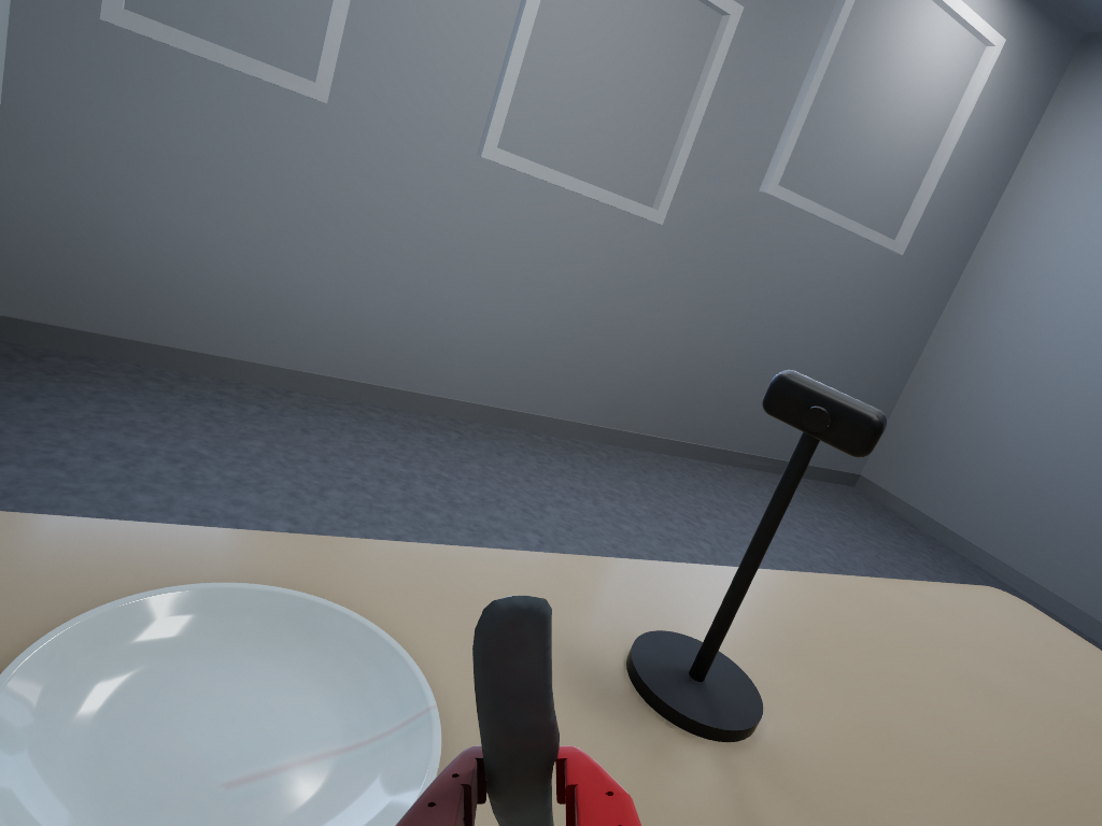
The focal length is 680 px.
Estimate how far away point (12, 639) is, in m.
0.340
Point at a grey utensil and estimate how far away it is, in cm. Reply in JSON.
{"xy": [508, 718], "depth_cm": 13.9}
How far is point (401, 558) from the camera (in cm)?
52.4
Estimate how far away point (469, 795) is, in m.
0.144
